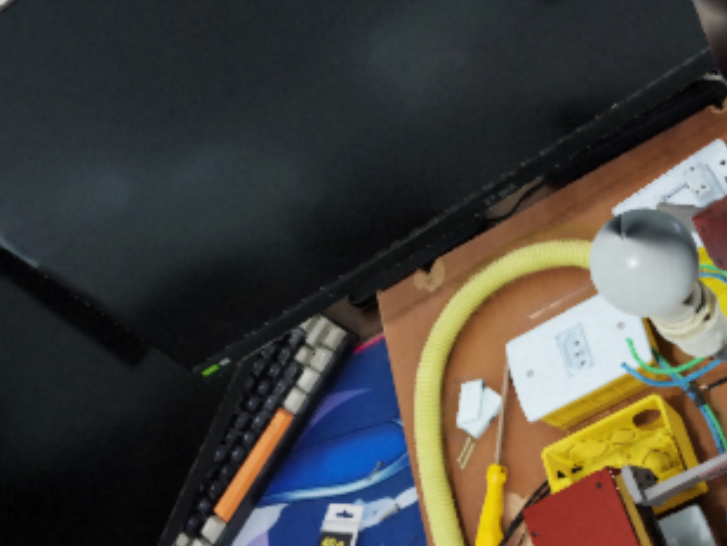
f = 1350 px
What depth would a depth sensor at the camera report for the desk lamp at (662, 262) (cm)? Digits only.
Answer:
73.8
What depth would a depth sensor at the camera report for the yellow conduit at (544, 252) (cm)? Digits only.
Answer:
119.7
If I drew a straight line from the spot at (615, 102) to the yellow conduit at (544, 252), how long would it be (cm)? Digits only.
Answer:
23.9
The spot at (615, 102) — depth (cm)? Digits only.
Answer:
98.5
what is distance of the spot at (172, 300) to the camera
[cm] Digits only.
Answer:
108.0
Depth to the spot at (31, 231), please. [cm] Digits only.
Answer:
100.8
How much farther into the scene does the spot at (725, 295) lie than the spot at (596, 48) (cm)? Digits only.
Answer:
15.1
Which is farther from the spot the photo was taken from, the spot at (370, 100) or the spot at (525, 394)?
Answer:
spot at (525, 394)
